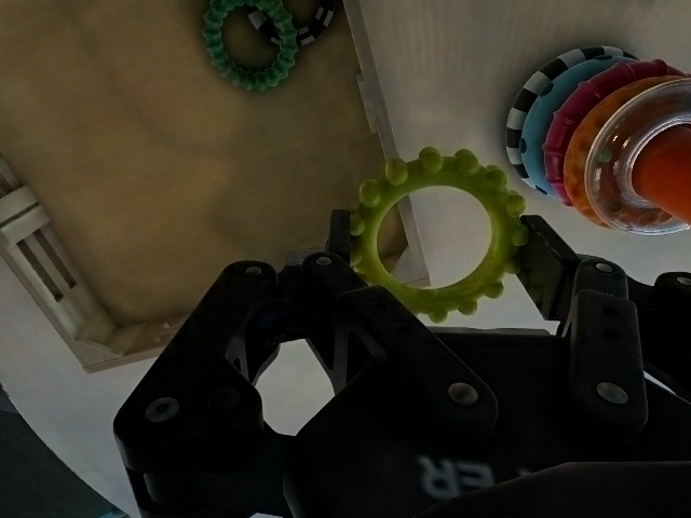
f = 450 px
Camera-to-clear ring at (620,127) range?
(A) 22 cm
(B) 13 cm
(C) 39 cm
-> A
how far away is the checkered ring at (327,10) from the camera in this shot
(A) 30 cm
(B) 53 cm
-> A
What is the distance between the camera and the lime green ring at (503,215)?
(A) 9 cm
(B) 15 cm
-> B
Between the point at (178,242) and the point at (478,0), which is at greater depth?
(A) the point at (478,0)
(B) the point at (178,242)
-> B
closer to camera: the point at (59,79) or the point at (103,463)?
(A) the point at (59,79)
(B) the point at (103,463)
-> A
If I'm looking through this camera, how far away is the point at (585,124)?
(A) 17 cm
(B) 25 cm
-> B
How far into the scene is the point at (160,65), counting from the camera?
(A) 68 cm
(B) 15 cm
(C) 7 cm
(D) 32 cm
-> D
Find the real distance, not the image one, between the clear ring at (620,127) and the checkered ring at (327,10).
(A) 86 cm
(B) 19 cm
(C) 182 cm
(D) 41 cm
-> B
